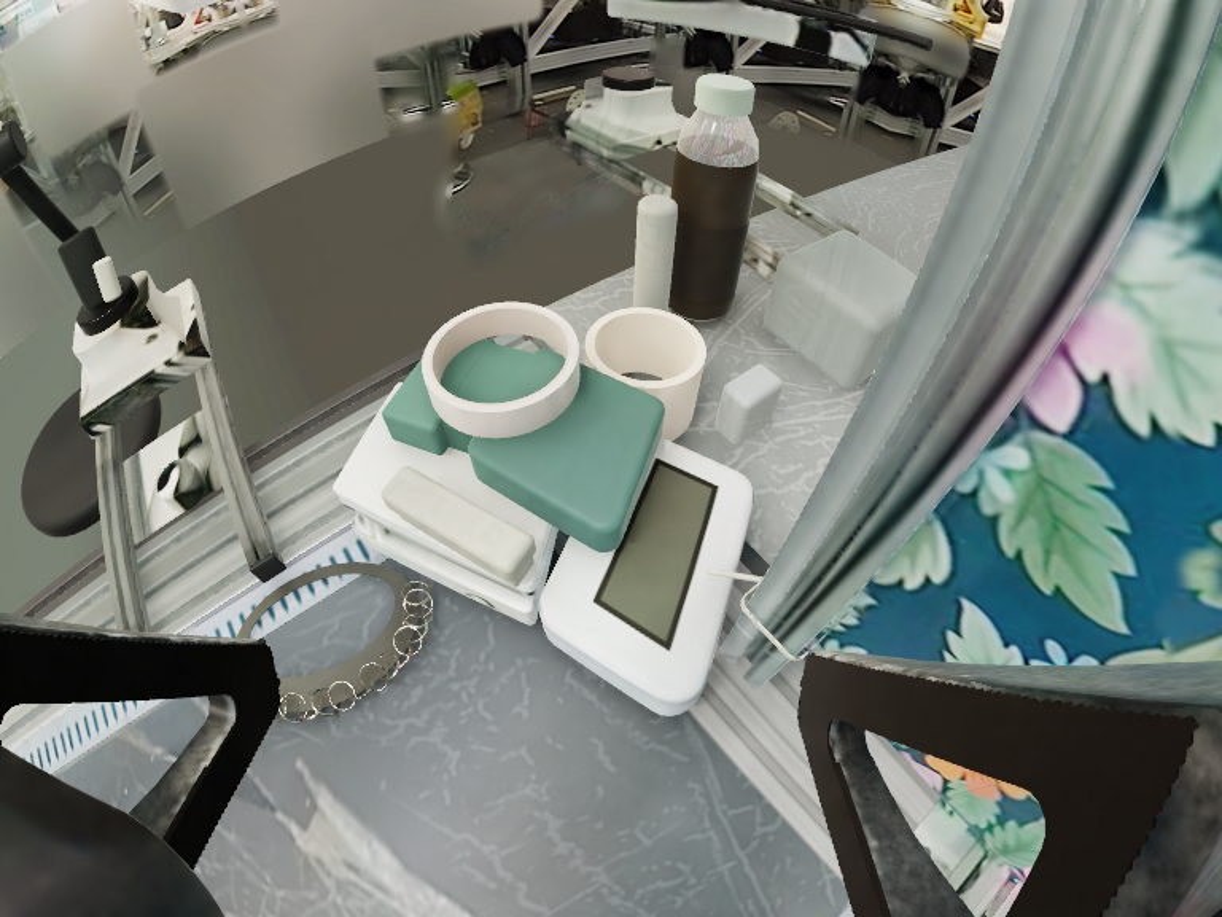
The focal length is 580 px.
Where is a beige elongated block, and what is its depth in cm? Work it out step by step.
Location: (470, 535)
Opposite edges: (447, 545), (472, 501)
Apparent size = sqrt((472 - 447)^2 + (545 - 501)^2) = 51 px
True size: about 2.6 cm
Depth = focal length * true size / apparent size = 580 * 2.6 / 51 = 29.6 cm
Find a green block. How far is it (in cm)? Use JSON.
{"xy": [592, 491], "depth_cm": 29.0}
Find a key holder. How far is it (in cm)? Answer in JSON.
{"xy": [304, 694], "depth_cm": 28.7}
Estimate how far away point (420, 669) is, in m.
0.304
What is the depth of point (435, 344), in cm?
32.2
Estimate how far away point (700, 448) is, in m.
0.402
